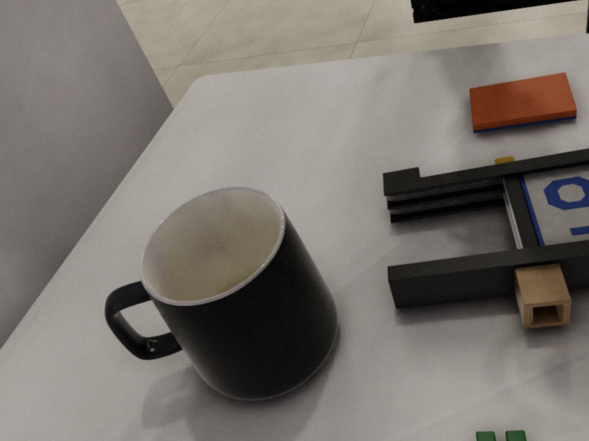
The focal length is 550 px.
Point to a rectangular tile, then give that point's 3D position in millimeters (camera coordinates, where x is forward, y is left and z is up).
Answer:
(515, 112), at (409, -162, 79)

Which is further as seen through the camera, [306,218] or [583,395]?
[306,218]

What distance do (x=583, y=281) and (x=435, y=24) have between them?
186.8 cm

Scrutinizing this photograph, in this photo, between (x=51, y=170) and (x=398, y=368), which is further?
(x=51, y=170)

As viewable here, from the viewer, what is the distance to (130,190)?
506mm

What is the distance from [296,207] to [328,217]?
30mm

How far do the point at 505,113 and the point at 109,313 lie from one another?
31.1 centimetres

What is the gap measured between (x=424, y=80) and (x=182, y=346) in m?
0.325

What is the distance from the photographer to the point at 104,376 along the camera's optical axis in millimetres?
358

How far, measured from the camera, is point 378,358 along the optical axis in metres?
0.307

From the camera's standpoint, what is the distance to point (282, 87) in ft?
1.823

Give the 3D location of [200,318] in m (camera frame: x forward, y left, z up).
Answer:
(0.259, 0.045, -0.047)

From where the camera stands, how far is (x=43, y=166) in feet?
1.638

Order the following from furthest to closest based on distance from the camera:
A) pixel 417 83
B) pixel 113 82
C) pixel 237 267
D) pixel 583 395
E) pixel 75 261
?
pixel 113 82 > pixel 417 83 > pixel 75 261 > pixel 237 267 > pixel 583 395

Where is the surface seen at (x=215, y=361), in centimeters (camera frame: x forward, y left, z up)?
(28.3, 4.1, -7.4)

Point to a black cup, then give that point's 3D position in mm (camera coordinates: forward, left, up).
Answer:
(249, 303), at (259, 21, -40)

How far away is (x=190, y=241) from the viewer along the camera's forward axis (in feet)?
1.069

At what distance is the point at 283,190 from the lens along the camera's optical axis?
43.9 cm

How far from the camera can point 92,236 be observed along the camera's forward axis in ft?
1.553
